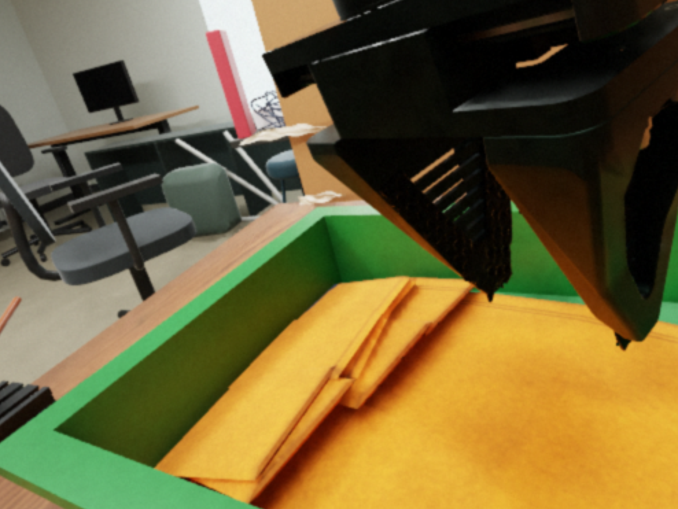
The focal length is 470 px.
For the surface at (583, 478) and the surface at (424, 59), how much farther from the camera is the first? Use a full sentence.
Compared with the surface at (424, 59), the surface at (583, 478) is farther from the lens by 13.0cm.
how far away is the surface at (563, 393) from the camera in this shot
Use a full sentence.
The surface at (563, 393) has a depth from the camera of 25.1cm.
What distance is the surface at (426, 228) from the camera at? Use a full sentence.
From where the picture was taken, the surface at (426, 228) is about 14.1cm away.
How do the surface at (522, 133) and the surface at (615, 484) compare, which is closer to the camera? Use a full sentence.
Between the surface at (522, 133) and the surface at (615, 484), the one closer to the camera is the surface at (522, 133).
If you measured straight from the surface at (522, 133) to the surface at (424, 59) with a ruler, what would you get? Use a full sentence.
Between the surface at (522, 133) and the surface at (424, 59), the distance is 2.2cm.
